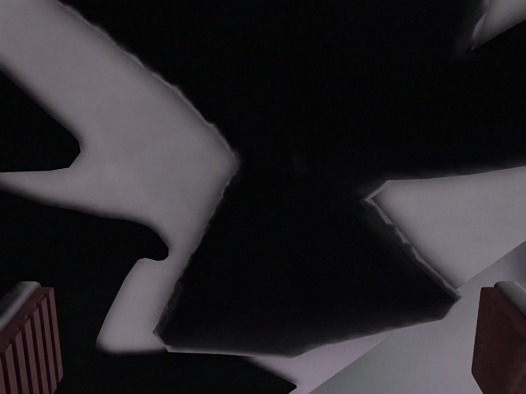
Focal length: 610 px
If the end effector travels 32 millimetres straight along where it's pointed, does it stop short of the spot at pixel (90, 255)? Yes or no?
No.

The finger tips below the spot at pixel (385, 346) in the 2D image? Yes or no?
No.

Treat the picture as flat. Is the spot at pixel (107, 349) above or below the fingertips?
Below.

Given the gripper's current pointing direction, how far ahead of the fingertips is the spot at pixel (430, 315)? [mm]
27

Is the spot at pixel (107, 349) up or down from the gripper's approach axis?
down

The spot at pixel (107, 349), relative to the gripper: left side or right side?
left

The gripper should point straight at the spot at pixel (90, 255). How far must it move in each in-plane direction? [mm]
42 left and 4 up

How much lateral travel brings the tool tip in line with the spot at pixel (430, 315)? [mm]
44 right

